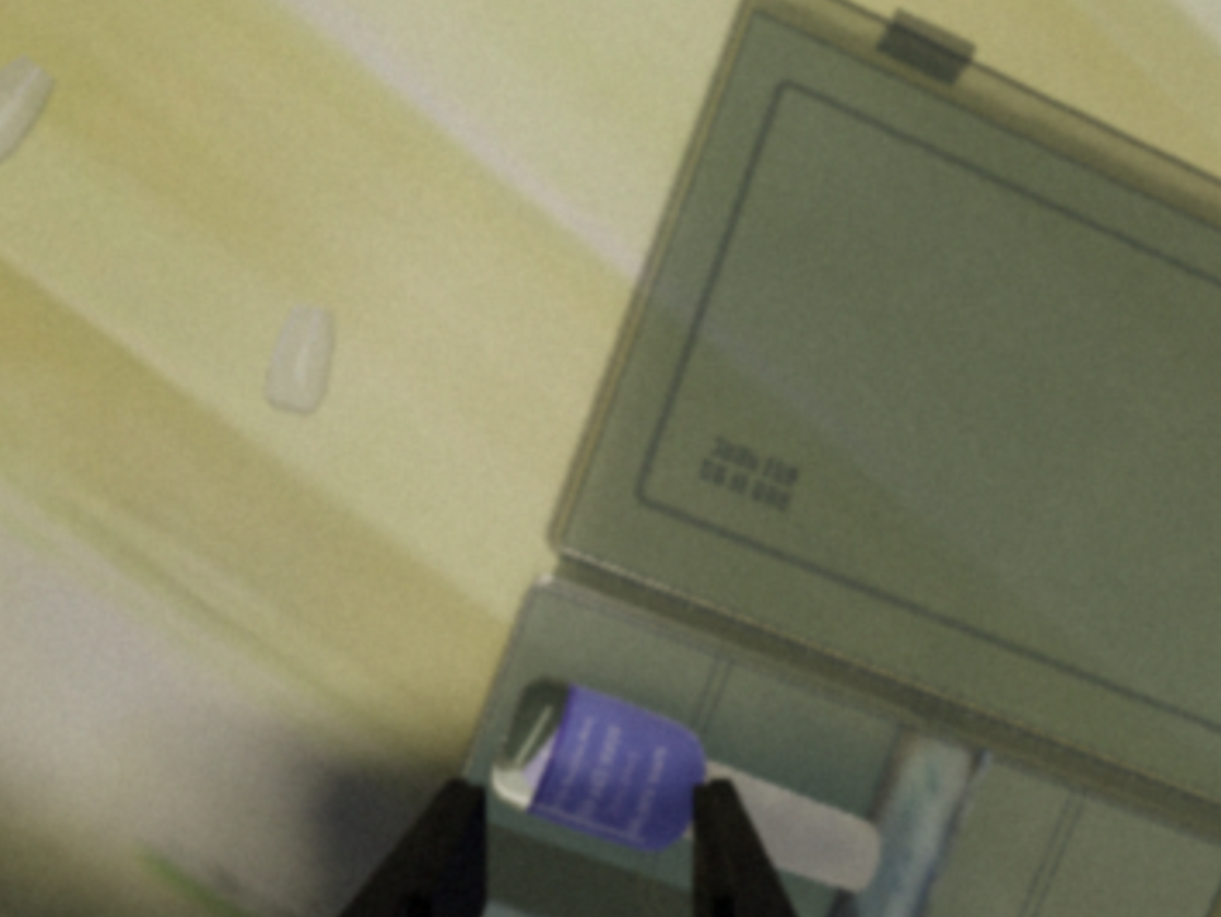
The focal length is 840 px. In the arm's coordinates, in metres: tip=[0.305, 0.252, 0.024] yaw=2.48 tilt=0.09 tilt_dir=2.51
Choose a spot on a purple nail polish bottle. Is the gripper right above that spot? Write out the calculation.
Purple nail polish bottle: pixel (629, 773)
Spot straight below the gripper: (586, 805)
Error right in the picture ≈ 0.008 m
Error up in the picture ≈ 0.006 m
Picture right, in the arm's axes = (cos(yaw), sin(yaw)) = (cos(2.48), sin(2.48)) = (-0.789, 0.614)
Picture up, in the arm's axes = (-sin(yaw), cos(yaw)) = (-0.614, -0.789)
Move = error right × picture right + error up × picture up = 0.008 × (-0.789, 0.614) + 0.006 × (-0.614, -0.789) = (-0.010, 0.000) m
New position = tip + move = (0.305, 0.252) + (-0.010, 0.000) = (0.295, 0.252) m
Distance to move = √((-0.010)² + 0.000²) = 0.010 m
Lined up (within 0.02 m)? 0.010 < 0.02, so yes
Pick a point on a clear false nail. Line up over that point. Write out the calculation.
Clear false nail: pixel (22, 91)
Spot straight below the gripper: (586, 805)
Error right in the picture ≈ -0.116 m
Error up in the picture ≈ 0.146 m
Picture right, in the arm's axes = (cos(yaw), sin(yaw)) = (cos(2.48), sin(2.48)) = (-0.789, 0.614)
Picture up, in the arm's axes = (-sin(yaw), cos(yaw)) = (-0.614, -0.789)
Move = error right × picture right + error up × picture up = -0.116 × (-0.789, 0.614) + 0.146 × (-0.614, -0.789) = (0.002, -0.186) m
New position = tip + move = (0.305, 0.252) + (0.002, -0.186) = (0.307, 0.066) m
Distance to move = √(0.002² + (-0.186)²) = 0.186 m
Lined up already (within 0.02 m)? 0.186 ≥ 0.02, so no
